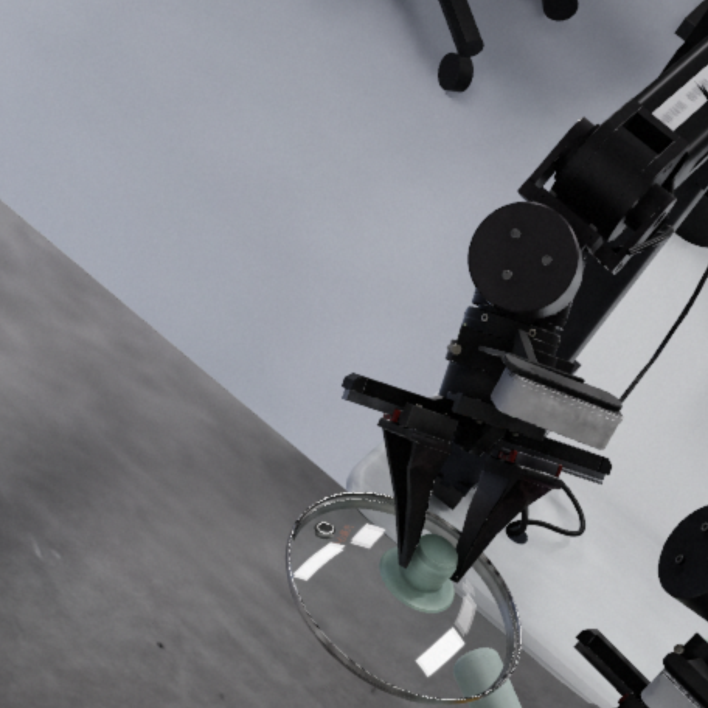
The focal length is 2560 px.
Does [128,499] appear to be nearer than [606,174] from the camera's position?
No

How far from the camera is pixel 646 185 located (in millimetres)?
1467

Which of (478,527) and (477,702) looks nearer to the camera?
(478,527)

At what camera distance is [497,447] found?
1.500 m

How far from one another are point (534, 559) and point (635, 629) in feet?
0.301

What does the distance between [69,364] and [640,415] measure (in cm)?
51.2

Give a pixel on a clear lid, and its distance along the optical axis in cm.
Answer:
(381, 617), 148.1 cm

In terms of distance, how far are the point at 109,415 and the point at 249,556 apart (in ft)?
0.473

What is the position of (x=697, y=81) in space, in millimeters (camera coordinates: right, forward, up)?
(209, 1565, 165)

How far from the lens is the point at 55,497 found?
68.46 inches

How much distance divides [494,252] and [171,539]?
1.448 ft

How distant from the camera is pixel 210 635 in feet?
5.637

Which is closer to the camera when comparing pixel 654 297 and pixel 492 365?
pixel 492 365

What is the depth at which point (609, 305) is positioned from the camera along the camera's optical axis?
69.85 inches

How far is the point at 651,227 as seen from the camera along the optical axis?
1.486 m

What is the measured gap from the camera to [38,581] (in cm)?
167.9

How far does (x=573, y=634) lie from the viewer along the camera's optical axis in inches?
74.29

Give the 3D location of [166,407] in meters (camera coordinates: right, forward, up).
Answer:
(-0.136, 1.854, -0.039)
